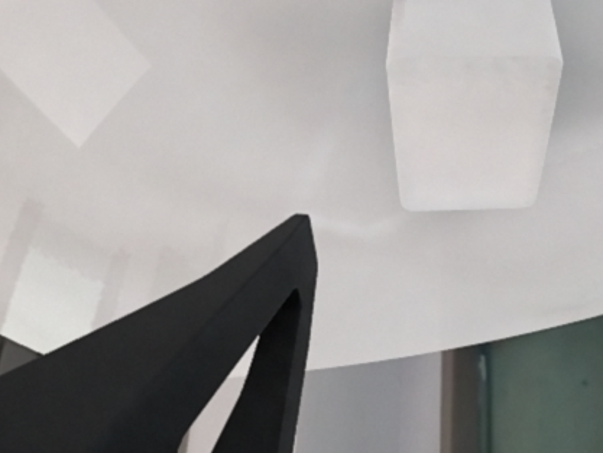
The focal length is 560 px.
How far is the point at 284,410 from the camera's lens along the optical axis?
0.094 meters

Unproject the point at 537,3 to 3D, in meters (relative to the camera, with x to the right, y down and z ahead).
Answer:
(0.045, -0.042, 0.095)

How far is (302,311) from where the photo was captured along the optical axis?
104 mm

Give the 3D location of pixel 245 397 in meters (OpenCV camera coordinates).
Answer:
(-0.011, 0.030, 0.096)

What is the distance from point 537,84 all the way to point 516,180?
0.032m

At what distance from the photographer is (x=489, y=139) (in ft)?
0.360

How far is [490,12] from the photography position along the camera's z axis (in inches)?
3.79

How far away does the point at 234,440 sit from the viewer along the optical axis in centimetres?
9.3

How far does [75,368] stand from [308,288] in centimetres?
5.8

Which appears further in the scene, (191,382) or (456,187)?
(456,187)

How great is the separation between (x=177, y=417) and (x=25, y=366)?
0.67 inches

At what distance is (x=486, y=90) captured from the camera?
0.097 m

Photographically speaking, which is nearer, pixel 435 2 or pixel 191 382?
pixel 191 382

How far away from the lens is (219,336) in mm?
69

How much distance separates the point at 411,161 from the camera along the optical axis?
0.396ft

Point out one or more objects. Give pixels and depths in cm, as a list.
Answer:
- small white charger cube (505, 68): 9.2 cm

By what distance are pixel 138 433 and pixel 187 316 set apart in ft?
0.062

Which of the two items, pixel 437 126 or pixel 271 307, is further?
pixel 437 126
